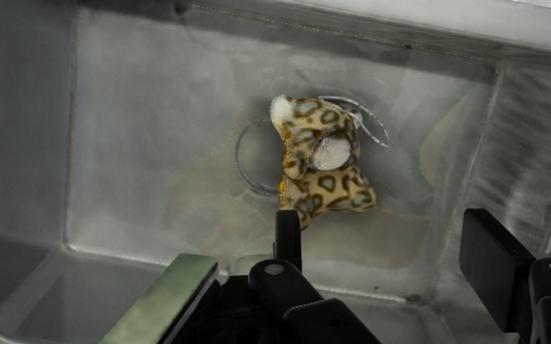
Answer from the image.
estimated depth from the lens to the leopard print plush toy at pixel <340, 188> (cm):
25
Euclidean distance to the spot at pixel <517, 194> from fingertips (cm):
10
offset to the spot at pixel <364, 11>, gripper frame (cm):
0 to the left, 7 up, 3 forward
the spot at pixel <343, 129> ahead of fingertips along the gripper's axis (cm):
8
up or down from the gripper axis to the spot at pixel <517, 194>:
down
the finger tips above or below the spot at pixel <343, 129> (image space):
below
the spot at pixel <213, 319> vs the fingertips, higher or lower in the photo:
lower
